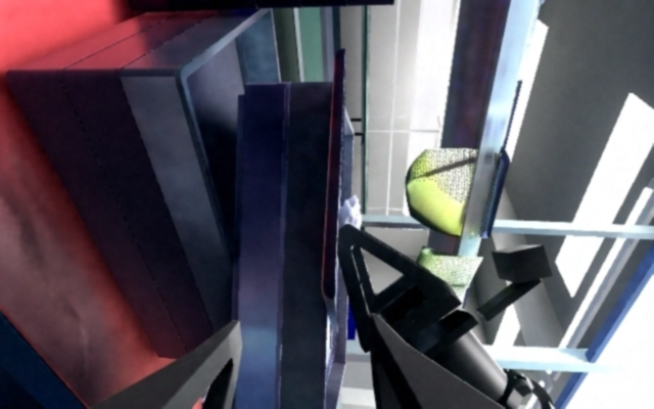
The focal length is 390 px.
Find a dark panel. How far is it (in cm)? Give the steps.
Location: (338, 104)
Opposite edges: (329, 319), (339, 49)
Apparent size = √((339 - 329)² + (319 - 49)²) = 270 px
Actual size ≈ 16.8 cm
Depth = focal length · actual size / apparent size = 390 · 16.8 / 270 = 24.3 cm
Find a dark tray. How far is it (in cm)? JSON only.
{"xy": [258, 186], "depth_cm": 29.6}
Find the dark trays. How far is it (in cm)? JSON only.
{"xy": [74, 103], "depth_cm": 23.8}
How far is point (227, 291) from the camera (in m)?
0.33
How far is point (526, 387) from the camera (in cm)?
26.7
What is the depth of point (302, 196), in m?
0.29
